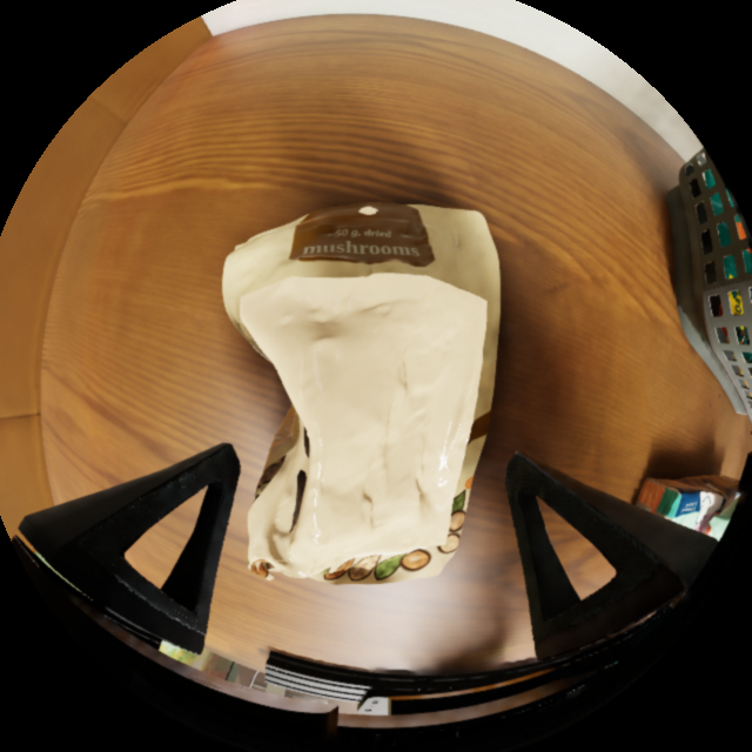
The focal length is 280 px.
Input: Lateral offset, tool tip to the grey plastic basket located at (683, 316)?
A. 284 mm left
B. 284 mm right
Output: B. 284 mm right
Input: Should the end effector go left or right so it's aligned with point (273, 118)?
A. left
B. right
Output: A. left
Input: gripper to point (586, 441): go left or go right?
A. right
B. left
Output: A. right
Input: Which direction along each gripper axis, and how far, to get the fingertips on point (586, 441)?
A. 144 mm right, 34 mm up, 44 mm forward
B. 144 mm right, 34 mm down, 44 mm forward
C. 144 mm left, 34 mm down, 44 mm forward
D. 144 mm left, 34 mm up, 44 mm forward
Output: B. 144 mm right, 34 mm down, 44 mm forward
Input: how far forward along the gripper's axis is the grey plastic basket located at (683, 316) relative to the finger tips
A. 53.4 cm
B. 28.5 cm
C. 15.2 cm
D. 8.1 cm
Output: D. 8.1 cm
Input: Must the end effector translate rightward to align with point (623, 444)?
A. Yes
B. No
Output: A. Yes
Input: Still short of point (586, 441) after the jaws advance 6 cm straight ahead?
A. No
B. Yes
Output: A. No
